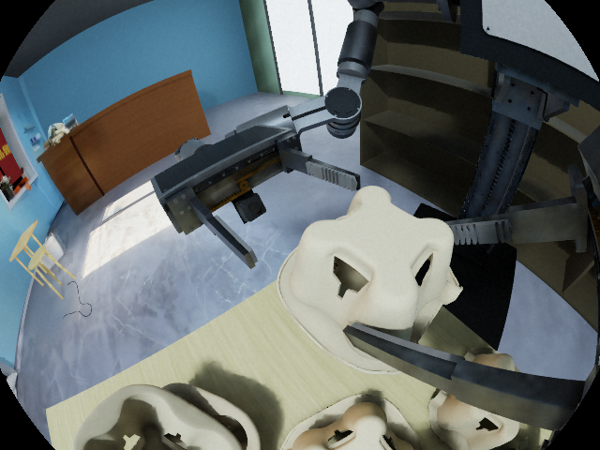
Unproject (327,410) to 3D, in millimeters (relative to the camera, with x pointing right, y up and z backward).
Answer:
(24, -162, -154)

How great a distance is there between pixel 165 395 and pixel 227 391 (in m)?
0.077

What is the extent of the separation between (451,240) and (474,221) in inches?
0.83

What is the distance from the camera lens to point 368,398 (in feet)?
0.514

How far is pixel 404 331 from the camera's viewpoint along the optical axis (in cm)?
9.1

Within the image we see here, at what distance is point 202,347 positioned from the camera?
0.212 metres

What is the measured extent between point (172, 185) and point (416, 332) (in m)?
0.224

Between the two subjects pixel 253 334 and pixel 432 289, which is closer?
pixel 432 289

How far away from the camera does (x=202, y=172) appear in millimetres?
195

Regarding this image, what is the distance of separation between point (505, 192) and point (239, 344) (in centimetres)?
77.7

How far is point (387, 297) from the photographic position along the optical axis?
0.272 feet

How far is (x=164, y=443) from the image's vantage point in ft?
0.328

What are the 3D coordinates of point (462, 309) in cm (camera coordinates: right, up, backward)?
(50.8, -26.5, -55.6)

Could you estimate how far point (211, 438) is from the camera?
10.7cm

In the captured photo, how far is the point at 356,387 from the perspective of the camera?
0.550 feet

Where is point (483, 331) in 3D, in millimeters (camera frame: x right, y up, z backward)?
(558, -324, -487)

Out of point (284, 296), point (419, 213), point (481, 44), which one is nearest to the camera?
point (284, 296)

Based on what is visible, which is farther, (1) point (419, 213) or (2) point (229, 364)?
(1) point (419, 213)

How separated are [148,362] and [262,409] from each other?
150 mm

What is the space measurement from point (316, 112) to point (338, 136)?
0.098 m

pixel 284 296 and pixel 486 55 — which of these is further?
pixel 486 55

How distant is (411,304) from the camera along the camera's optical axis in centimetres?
8.2

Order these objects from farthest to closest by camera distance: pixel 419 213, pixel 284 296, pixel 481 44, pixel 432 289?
pixel 419 213, pixel 481 44, pixel 284 296, pixel 432 289
